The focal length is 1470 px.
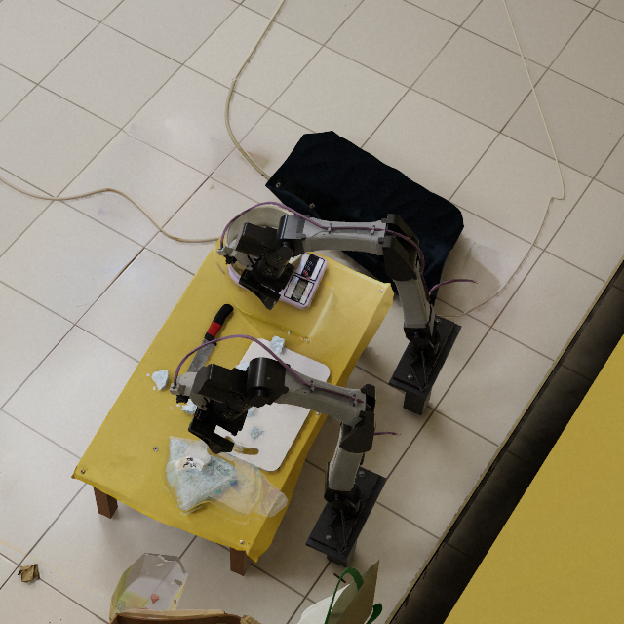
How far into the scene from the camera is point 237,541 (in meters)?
3.24

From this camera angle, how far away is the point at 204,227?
4.01m

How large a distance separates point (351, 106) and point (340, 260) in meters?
0.55

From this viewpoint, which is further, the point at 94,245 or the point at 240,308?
the point at 94,245

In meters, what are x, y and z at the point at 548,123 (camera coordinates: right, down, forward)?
(0.686, -0.548, 4.260)

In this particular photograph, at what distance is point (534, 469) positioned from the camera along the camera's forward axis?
11.920ft

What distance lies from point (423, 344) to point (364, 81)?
3.905ft

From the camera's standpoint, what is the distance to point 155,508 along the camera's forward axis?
10.754 feet

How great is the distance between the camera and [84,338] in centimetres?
379.5

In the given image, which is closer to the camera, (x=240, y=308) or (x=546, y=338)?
(x=240, y=308)

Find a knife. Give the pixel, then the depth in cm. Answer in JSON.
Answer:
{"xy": [211, 333], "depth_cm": 352.3}

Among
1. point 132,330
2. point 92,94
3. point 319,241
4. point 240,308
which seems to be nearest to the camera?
point 319,241

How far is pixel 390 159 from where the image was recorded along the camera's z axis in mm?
4163

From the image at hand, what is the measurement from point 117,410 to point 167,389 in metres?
0.13

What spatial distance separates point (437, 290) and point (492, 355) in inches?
8.93

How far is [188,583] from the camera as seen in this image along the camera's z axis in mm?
3434

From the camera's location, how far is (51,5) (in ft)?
14.59

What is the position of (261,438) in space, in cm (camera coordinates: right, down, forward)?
(-11.6, 29.1, 337.7)
